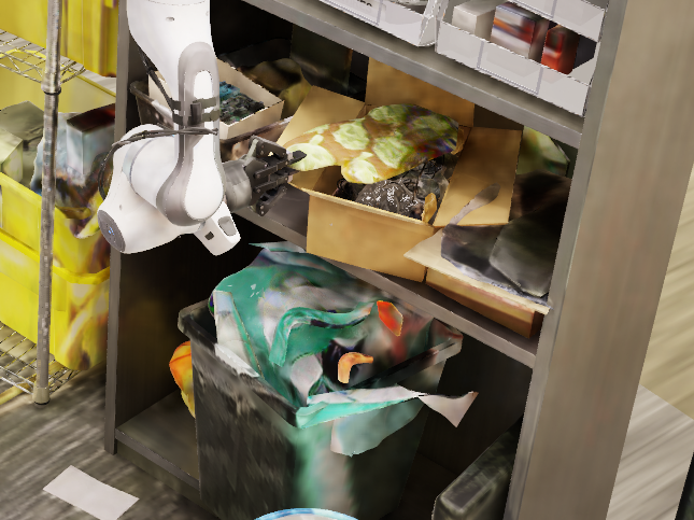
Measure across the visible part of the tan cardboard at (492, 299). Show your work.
Real size ≈ 22.5 cm
Opposite edges: (419, 243), (535, 332)
Size in pixels = √((535 − 419)² + (332 − 243)²) = 146 px
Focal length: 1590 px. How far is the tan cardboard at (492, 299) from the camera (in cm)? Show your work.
Depth = focal length × real size / size in pixels = 1590 × 22.5 / 146 = 245.0 cm
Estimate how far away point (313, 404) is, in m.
2.637
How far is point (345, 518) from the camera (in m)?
2.636
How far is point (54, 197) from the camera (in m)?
2.989
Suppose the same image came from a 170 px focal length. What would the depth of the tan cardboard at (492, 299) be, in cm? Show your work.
Depth = focal length × real size / size in pixels = 170 × 22.5 / 146 = 26.2 cm
